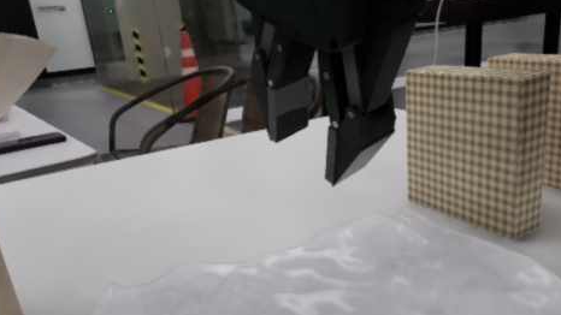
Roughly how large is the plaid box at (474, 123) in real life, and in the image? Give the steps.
Actual size ≈ 10.5 cm
Endpoints: (469, 223), (478, 67)
Size in pixels = sqrt((478 - 469)^2 + (223 - 67)^2) = 156 px
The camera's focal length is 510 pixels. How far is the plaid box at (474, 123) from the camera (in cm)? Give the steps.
Distance from the camera = focal length * actual size / size in pixels = 510 * 10.5 / 156 = 34.3 cm
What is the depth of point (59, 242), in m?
0.388
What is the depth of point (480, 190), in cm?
34.0
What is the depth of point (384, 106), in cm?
25.7
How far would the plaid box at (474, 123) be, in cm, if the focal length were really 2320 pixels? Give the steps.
Distance from the camera = focal length * actual size / size in pixels = 2320 * 10.5 / 156 = 156.2 cm
